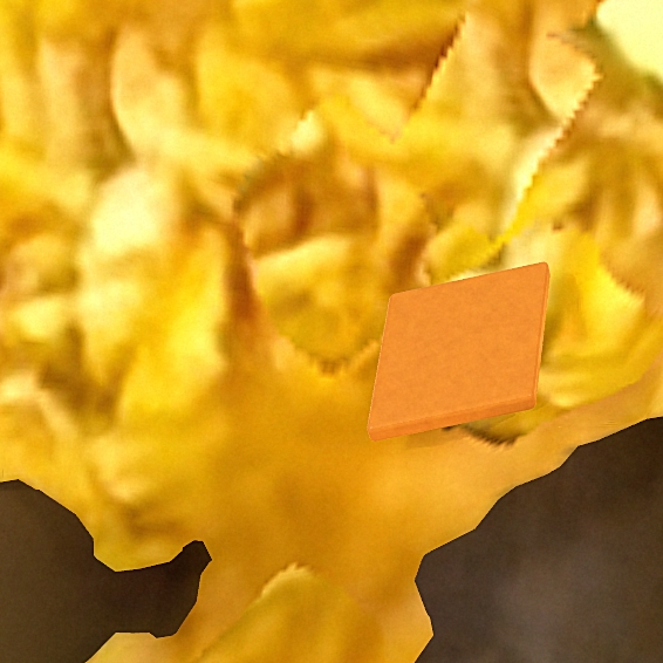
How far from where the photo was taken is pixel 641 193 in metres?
0.390

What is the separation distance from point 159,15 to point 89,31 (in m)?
0.015

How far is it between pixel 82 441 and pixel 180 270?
41 mm

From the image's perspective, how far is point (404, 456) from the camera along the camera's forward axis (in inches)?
14.91

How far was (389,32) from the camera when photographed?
1.311 feet

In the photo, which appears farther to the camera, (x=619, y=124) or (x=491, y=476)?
(x=619, y=124)

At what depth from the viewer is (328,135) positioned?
0.400 metres

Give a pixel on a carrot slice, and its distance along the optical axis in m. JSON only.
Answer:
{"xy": [476, 351], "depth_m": 0.375}

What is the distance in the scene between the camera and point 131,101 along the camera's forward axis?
0.395 metres

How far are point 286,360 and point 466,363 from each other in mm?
40

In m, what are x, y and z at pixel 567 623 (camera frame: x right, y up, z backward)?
(0.047, -0.058, -0.377)

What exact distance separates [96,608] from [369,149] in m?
0.111

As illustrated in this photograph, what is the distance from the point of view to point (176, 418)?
1.280ft

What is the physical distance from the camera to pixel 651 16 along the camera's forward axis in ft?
1.317

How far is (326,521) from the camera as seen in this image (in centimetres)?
37.1

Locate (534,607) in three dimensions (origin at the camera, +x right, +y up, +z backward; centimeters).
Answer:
(4.1, -5.5, -38.1)
